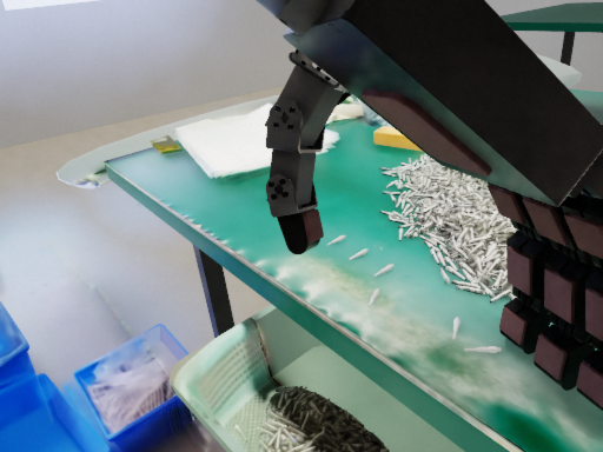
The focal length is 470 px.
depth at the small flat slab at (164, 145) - 91.9 centimetres
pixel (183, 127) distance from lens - 98.3 centimetres
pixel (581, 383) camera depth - 28.7 centimetres
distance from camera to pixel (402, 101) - 20.6 centimetres
